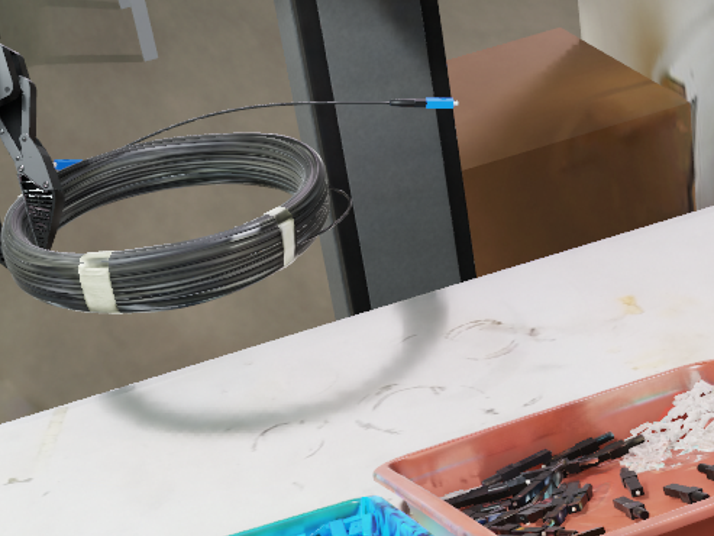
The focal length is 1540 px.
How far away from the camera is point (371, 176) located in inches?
63.62

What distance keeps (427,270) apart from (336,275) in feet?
0.33

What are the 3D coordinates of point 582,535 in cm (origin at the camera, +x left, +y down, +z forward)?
(-13.5, 16.0, 92.9)

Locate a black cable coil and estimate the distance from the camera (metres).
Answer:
(129,164), 1.325 metres

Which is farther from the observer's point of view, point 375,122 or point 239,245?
point 375,122

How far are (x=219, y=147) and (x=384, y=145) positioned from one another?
32.2 centimetres

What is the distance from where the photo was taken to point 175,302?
1.13 m

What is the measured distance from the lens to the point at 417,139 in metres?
1.62

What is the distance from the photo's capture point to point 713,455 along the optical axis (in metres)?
1.05

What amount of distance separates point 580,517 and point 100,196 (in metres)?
0.54

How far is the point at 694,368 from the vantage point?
1.13 m

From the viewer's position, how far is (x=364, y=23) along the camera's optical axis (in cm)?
154.8

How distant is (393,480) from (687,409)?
0.767 ft

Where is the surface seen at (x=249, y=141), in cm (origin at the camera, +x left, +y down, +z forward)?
(9.1, -10.7, 130.7)

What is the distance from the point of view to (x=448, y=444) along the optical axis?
1100 millimetres

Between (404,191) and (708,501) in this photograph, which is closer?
(708,501)

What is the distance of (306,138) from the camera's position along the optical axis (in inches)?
64.47

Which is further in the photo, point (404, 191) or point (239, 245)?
point (404, 191)
